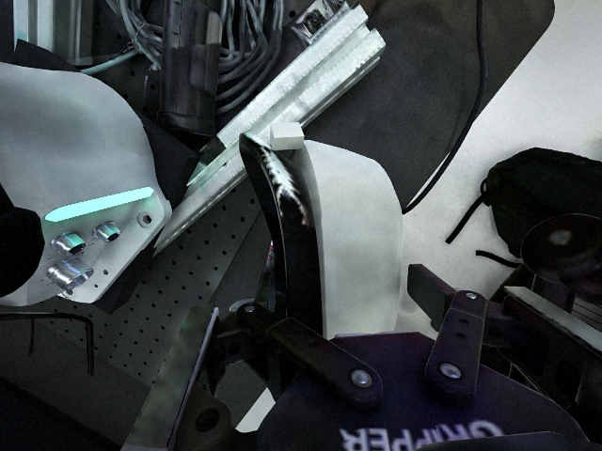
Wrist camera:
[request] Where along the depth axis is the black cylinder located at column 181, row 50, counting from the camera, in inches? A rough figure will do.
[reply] Roughly 8 in.
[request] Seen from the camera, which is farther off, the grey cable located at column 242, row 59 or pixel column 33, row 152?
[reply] The grey cable located at column 242, row 59.
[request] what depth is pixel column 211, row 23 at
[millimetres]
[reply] Roughly 203 mm.
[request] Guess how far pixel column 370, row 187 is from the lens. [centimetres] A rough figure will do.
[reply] Roughly 13 cm.
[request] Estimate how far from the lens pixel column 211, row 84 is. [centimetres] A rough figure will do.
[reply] Roughly 22 cm.
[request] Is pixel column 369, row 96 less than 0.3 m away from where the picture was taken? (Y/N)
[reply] Y.
